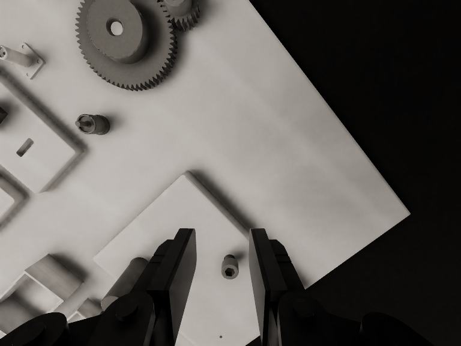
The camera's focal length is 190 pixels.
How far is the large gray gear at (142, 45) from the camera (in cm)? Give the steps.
Actual span ≈ 6.3 cm
Opposite edges: (79, 45), (177, 45)
Span in the image = 177 − 79 = 98 px
Depth = focal length × actual span / span in the image = 190 × 6.3 / 98 = 12.2 cm
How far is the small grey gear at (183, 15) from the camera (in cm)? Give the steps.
Actual span ≈ 2.2 cm
Opposite edges: (165, 15), (199, 15)
Span in the image = 199 − 165 = 34 px
Depth = focal length × actual span / span in the image = 190 × 2.2 / 34 = 12.3 cm
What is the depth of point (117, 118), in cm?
14.1
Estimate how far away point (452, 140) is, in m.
0.150
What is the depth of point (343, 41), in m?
0.136
